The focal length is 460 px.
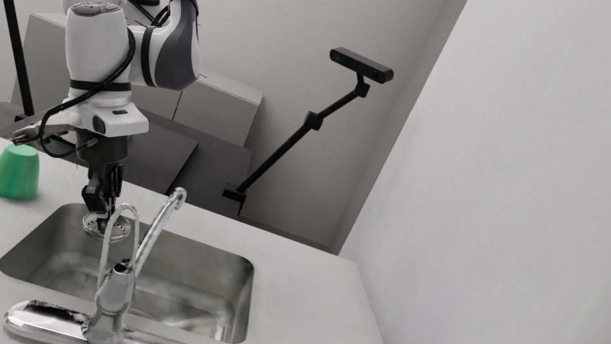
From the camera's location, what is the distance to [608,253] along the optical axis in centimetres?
47.6

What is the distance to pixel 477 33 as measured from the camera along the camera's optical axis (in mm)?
949

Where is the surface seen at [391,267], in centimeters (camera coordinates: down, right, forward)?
(19.2, 17.3, 93.1)

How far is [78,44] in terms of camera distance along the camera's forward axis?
0.64 meters

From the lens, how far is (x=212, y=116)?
2455 mm

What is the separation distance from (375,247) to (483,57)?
0.46 metres

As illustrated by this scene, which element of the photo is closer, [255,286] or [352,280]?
[255,286]

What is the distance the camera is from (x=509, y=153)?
69.7 cm

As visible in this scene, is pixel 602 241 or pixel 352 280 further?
pixel 352 280

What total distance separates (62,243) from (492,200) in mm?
776

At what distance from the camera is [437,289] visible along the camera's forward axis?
2.446 ft

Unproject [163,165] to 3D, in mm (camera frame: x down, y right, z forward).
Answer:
(-17, -401, 1303)

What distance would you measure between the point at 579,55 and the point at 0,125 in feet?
4.25

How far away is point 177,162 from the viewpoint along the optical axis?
1.36m

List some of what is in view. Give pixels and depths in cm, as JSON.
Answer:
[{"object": "tap spout", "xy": [180, 196], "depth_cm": 74.4}, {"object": "green cup", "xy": [22, 162], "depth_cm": 78.8}]

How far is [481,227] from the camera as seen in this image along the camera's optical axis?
0.69 meters

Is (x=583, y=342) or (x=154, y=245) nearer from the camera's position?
(x=583, y=342)

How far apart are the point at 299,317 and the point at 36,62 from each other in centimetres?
218.4
